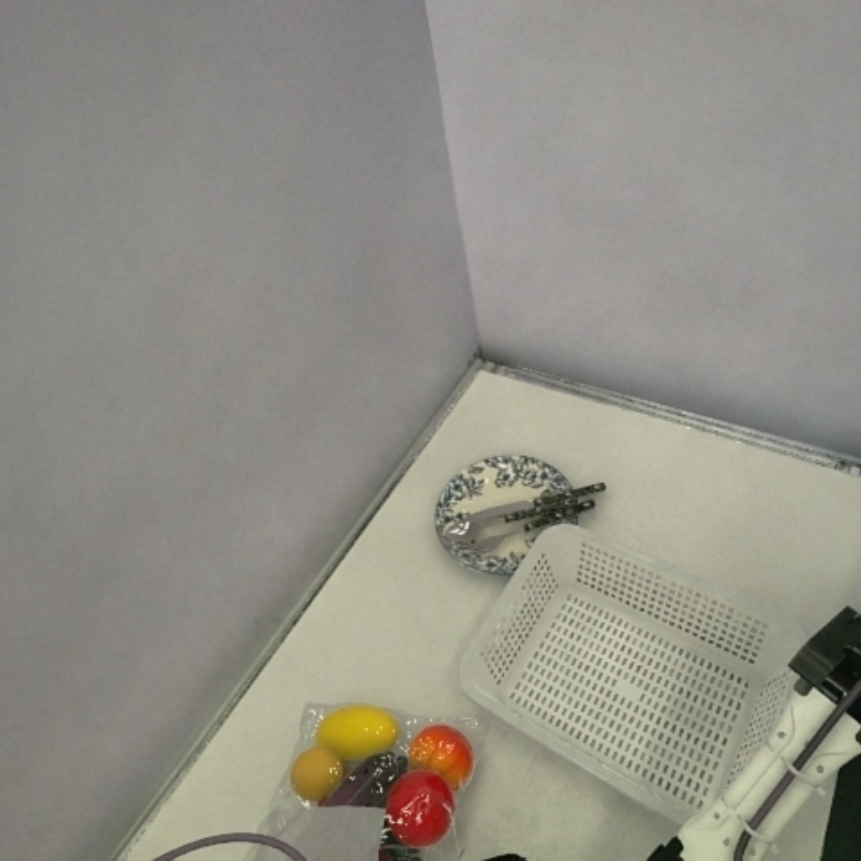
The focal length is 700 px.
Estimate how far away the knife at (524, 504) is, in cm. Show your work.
Actual size ≈ 22.4 cm
Edge pixels: (463, 519), (606, 486)
Apparent size = √((606 - 463)² + (519 - 486)²) = 147 px
Distance from the camera = focal length · actual size / apparent size = 700 · 22.4 / 147 = 106.7 cm
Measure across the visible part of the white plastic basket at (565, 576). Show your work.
Actual size ≈ 27.2 cm
Edge pixels: (573, 765), (689, 572)
Apparent size = √((689 - 573)² + (765 - 572)²) = 225 px
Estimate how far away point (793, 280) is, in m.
0.955
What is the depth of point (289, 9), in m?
0.729
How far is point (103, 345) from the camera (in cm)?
65.4
